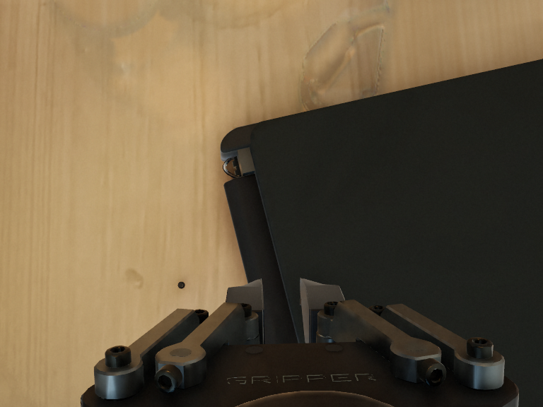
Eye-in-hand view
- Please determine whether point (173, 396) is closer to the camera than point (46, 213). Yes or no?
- yes
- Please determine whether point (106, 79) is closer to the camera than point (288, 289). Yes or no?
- no
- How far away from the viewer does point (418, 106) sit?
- about 0.281 metres
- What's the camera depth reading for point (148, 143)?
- about 0.299 metres
